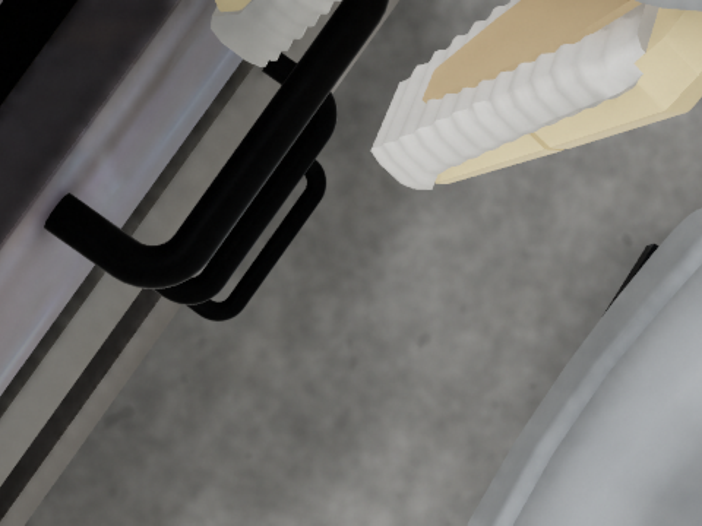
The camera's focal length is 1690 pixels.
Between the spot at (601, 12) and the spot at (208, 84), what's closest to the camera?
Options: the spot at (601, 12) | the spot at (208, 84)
the spot at (601, 12)
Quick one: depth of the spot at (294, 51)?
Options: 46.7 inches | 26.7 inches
26.7 inches
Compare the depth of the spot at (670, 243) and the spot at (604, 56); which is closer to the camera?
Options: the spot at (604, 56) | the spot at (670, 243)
the spot at (604, 56)
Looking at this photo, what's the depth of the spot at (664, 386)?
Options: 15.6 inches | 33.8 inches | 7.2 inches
33.8 inches
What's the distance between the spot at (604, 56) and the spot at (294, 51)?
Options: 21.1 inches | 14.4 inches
14.4 inches
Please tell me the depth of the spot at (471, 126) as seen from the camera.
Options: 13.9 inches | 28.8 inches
13.9 inches
